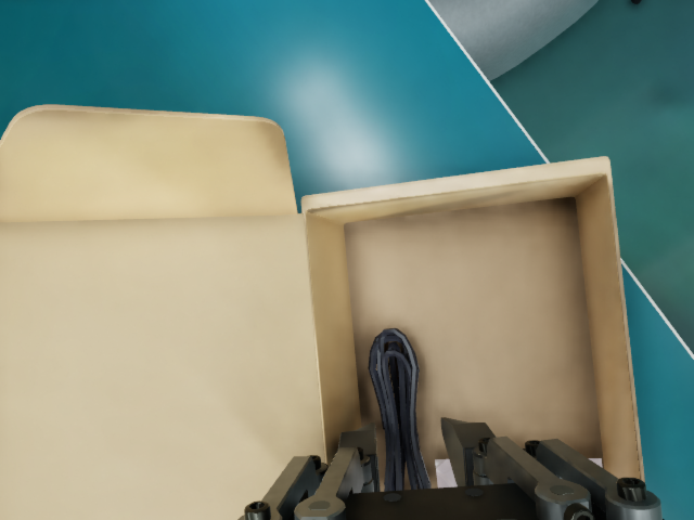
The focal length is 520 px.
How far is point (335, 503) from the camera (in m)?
0.114
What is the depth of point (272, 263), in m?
0.177
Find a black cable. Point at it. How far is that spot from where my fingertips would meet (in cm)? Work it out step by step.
Where the fingertips would meet: pixel (407, 423), depth ≈ 22.3 cm
Black cable: pixel (400, 418), depth ≈ 22.3 cm
Forward = object depth - fingertip depth = 22.3 - 22.3 = 0.0 cm
Right of the fingertips ≈ -0.3 cm
Down from the fingertips ≈ -0.2 cm
Distance = √(forward² + right² + down²) = √(0.0² + (-0.3)² + (-0.2)²) = 0.4 cm
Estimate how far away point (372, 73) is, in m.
0.235
